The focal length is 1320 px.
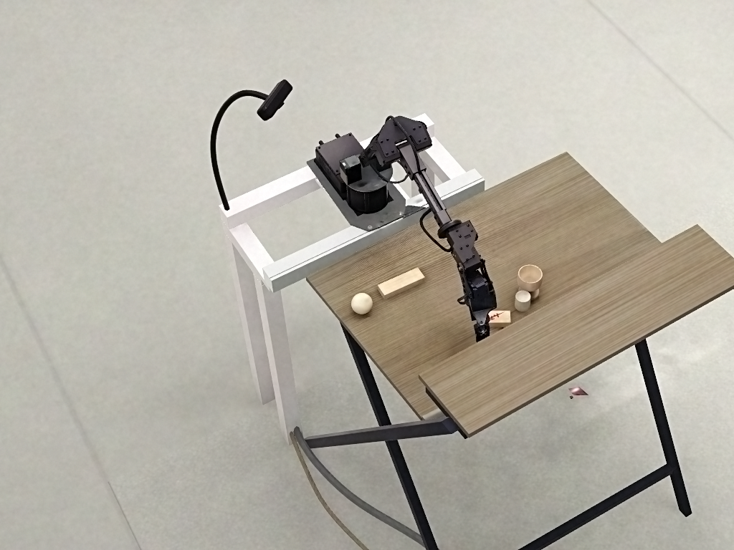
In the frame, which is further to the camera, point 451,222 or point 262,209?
point 262,209

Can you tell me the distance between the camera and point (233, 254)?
285.0cm

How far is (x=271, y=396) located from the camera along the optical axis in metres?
3.295

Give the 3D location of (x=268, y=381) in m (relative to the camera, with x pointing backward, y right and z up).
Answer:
(-3.243, -0.242, -0.262)

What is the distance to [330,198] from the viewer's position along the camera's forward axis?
9.099 ft

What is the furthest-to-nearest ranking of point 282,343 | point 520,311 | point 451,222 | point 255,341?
point 255,341
point 282,343
point 520,311
point 451,222

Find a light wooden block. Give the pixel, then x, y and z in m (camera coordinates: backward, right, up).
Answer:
(394, 286), at (-2.584, 0.054, -0.023)

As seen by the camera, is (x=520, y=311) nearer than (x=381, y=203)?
Yes

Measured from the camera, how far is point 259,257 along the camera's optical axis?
2729 millimetres

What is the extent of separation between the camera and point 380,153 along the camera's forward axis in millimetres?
2399

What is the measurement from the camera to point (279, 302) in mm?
2804

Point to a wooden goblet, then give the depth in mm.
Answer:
[525,281], 2556 mm

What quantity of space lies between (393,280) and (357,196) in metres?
0.214

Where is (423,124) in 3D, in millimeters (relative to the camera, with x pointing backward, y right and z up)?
(-2445, 104, 280)

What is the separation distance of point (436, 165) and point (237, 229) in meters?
0.459

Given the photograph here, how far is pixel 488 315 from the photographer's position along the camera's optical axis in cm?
241.1

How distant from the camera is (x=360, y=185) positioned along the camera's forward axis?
2674 millimetres

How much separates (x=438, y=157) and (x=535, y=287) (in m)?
0.485

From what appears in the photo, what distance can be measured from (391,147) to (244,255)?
49.9 cm
